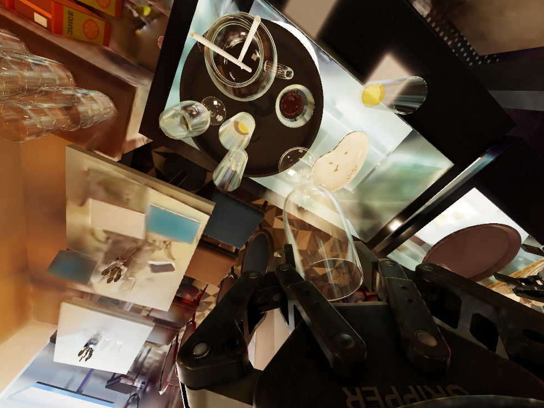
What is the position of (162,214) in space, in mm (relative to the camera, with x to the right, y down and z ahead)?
(-651, 63, 1167)

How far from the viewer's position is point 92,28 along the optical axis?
1.890 feet

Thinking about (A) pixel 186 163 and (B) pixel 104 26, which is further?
(A) pixel 186 163

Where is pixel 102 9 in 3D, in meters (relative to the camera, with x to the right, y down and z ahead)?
(-0.479, -0.550, 0.551)

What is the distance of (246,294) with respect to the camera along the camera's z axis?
3.77 inches

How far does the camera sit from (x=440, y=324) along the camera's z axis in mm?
99

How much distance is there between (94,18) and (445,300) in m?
0.970

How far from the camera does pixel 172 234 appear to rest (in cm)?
124.5

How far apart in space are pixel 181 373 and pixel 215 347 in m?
0.012

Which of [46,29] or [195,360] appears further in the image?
[46,29]

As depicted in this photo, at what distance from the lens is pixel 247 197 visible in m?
2.019

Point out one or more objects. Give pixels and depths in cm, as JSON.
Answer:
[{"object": "orange juice carton", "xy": [46, 15], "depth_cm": 47.1}, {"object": "stemmed glass", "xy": [320, 225], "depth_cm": 14.6}, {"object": "drinking glass", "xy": [296, 108], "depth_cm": 48.5}, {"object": "tall glass", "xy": [231, 139], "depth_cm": 44.2}]

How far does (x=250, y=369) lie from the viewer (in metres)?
0.068

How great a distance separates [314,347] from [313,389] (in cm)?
1.3

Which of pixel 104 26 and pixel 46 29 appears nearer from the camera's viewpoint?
pixel 46 29

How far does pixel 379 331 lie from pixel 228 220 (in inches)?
61.58

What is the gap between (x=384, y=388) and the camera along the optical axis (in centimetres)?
5.4

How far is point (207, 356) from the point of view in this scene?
0.064m
